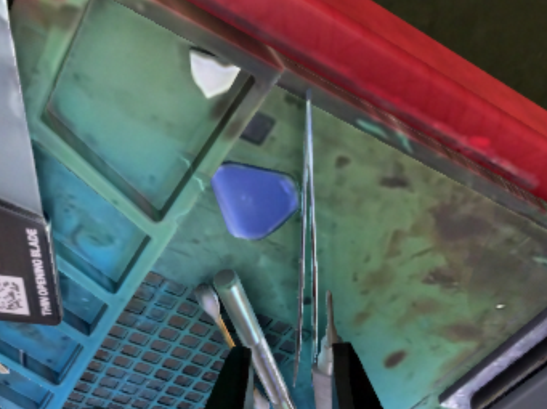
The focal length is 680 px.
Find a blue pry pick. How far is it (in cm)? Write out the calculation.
Location: (243, 194)
Endpoints: (215, 195), (294, 212)
Size in pixels = √((294 − 215)² + (212 − 195)²) = 81 px
Physical size ≈ 2.3 cm
Distance from the camera = focal length × physical size ÷ size in pixels = 680 × 2.3 ÷ 81 = 19.3 cm
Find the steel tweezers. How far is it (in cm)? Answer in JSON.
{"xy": [313, 230], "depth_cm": 19.2}
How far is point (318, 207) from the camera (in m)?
0.20
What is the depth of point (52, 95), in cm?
17.1
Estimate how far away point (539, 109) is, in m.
0.20
